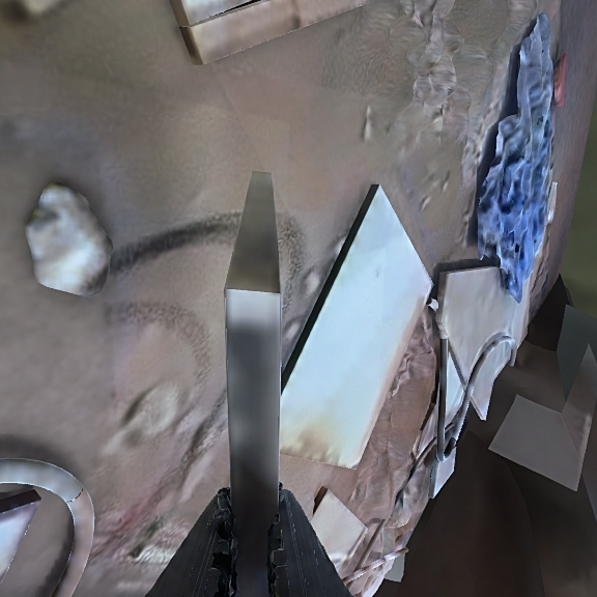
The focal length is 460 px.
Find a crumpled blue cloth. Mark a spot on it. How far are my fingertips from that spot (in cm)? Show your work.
Where the fingertips would meet: pixel (254, 512), depth ≈ 9.1 cm
Crumpled blue cloth: pixel (504, 235), depth ≈ 64.0 cm
Forward = object depth - fingertip depth = 64.0 - 9.1 = 54.9 cm
Right of the fingertips ≈ 29.6 cm
Down from the fingertips ≈ -13.0 cm
Straight-line distance = √(forward² + right² + down²) = √(54.9² + 29.6² + (-13.0)²) = 63.7 cm
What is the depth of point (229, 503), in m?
0.076
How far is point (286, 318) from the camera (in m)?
0.319
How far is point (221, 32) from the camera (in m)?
0.211
